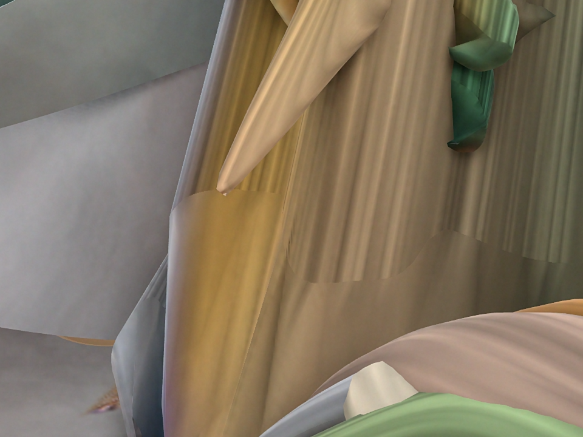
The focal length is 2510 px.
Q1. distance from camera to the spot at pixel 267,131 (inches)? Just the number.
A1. 43.1

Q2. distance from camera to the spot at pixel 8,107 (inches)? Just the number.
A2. 48.1

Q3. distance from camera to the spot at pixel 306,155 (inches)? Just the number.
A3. 46.4

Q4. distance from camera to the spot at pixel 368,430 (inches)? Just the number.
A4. 38.9

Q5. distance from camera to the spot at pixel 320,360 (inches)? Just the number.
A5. 46.0

